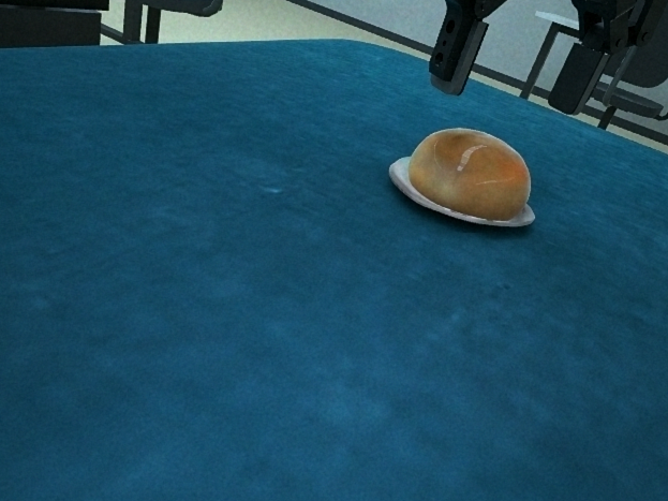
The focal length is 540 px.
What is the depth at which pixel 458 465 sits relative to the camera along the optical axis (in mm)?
163

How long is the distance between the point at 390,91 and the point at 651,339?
0.372 m

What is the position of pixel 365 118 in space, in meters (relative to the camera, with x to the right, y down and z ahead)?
(0.026, -0.109, 0.449)

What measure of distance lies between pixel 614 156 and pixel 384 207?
39.5cm

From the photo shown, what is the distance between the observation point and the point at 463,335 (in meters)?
0.222

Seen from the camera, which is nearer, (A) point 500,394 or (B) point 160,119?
(A) point 500,394

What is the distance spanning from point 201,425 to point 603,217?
34.8 centimetres

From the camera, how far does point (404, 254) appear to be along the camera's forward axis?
267 mm

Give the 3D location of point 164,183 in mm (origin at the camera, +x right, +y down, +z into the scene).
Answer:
(-82, -32, 262)

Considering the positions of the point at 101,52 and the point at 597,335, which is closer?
the point at 597,335

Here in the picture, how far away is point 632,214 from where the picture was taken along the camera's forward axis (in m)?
0.423

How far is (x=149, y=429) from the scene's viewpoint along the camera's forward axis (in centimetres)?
14.5

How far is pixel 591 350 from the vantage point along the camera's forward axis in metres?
0.238

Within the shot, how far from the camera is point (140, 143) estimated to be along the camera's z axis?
0.965 feet

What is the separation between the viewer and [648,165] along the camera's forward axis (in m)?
0.586

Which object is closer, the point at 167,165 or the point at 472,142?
the point at 167,165

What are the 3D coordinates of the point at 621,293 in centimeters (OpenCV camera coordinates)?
(15.6, 2.3, 29.6)

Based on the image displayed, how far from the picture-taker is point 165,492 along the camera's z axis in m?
0.131

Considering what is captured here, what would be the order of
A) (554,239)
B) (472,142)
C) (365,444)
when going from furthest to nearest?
(554,239), (472,142), (365,444)

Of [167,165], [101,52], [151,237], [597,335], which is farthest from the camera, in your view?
[101,52]

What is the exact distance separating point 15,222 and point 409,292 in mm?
159

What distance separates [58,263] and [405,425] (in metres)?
0.132

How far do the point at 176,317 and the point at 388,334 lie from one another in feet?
0.259
